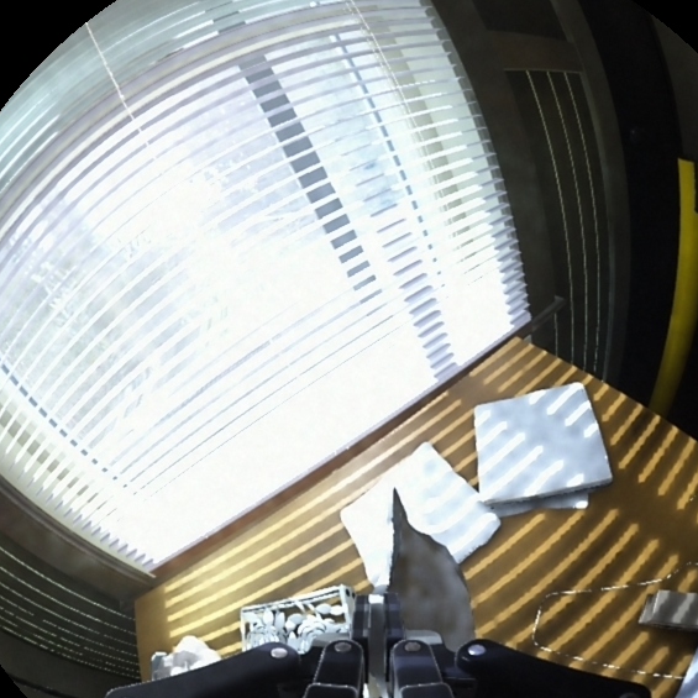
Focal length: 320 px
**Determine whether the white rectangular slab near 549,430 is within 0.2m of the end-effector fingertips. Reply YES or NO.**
NO.

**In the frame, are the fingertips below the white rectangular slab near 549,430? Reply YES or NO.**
YES.

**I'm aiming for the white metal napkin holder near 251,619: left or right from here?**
Left.

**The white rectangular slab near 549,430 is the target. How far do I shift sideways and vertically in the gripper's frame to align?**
Right: 0.220m; up: 0.078m.

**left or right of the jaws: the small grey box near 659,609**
Right.

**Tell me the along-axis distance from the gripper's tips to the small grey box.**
0.053m.

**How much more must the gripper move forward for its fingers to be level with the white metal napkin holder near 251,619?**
0.207m.

